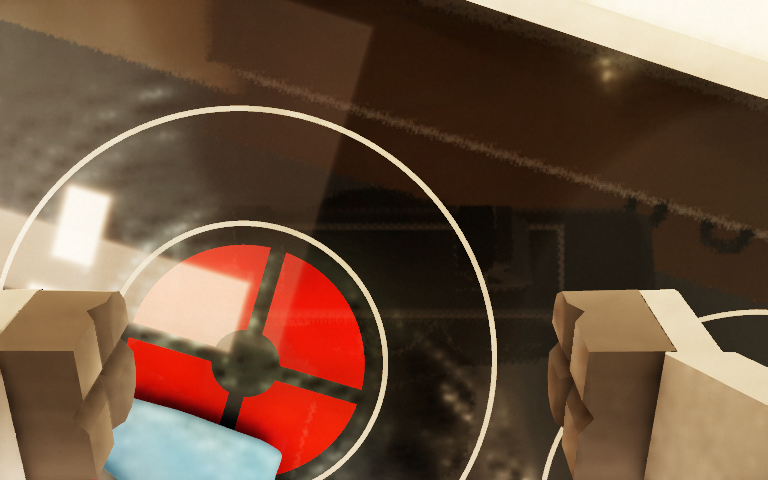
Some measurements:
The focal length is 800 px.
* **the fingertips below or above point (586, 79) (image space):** below
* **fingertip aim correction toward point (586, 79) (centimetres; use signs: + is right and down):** [5, -2]
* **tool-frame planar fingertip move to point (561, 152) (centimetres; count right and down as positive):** [4, 0]
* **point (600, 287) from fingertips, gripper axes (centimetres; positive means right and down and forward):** [5, 2, 6]
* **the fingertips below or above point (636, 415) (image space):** above
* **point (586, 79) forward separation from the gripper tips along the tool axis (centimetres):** 7
